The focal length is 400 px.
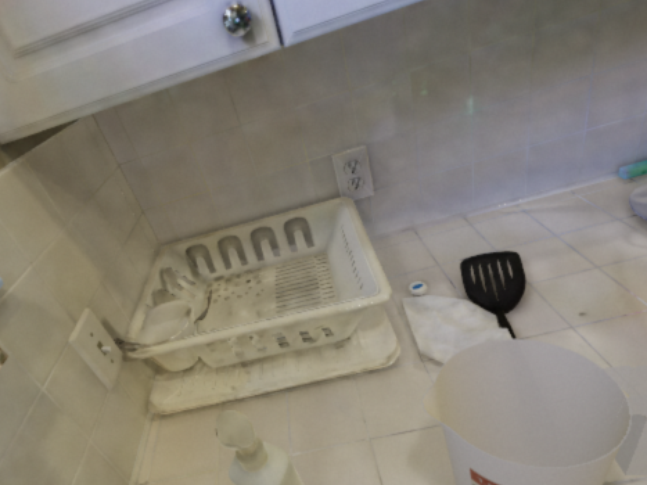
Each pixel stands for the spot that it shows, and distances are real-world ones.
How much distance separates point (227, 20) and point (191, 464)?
59.4 centimetres

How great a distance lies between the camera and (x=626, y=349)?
607 mm

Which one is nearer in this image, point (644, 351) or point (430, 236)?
point (644, 351)

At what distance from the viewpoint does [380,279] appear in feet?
2.074

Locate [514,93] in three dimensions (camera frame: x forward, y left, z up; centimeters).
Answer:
(85.4, -35.9, 28.6)

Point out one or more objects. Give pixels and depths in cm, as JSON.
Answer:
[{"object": "black slotted spatula", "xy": [473, 291], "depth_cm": 72.6}, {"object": "white dish rack", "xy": [291, 280], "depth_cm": 84.6}, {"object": "translucent white plastic container", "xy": [534, 469], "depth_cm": 30.6}]

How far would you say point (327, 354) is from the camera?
691mm

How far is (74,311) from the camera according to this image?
0.521 m

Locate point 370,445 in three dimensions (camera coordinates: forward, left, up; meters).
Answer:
(0.545, -0.060, -0.278)

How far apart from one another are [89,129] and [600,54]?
96.6 cm

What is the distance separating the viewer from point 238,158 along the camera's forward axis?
0.825 meters

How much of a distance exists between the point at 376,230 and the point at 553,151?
1.290 ft

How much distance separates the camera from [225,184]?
0.848 meters

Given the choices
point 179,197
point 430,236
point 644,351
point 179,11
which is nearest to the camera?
point 179,11

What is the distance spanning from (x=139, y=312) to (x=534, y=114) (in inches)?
34.06

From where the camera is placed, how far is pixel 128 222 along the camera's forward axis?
2.501 feet

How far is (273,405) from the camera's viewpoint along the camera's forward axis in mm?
626

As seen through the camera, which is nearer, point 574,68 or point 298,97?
point 298,97
